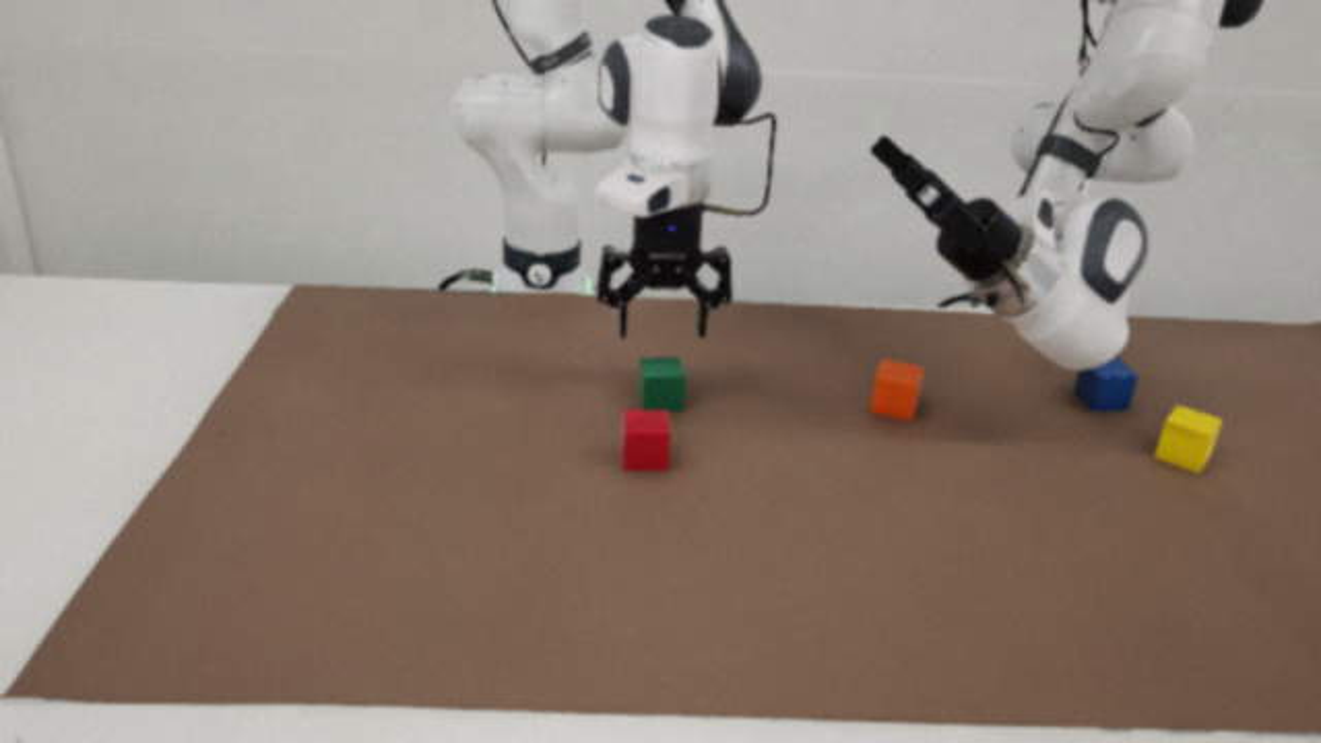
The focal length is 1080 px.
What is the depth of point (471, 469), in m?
1.143
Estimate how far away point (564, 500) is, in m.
1.100
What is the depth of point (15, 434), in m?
1.164
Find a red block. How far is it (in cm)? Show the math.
Position in the image: (647, 430)
Edges: (646, 411), (646, 470)
Span in the image = 470 - 411 = 59 px
Physical span ≈ 6.3 cm
Distance = focal length * physical span / span in the image = 1080 * 6.3 / 59 = 115.3 cm
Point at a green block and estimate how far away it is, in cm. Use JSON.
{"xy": [665, 393], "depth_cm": 125.5}
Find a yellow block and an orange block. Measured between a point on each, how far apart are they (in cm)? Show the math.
Yellow block: pixel (1194, 428), depth ≈ 119.0 cm
Orange block: pixel (894, 395), depth ≈ 126.8 cm
Offset across the image ≈ 31.4 cm
Depth offset = 126.8 - 119.0 = 7.8 cm
Distance = sqrt(offset across the image^2 + depth offset^2) = sqrt(31.4^2 + 7.8^2) = 32.4 cm
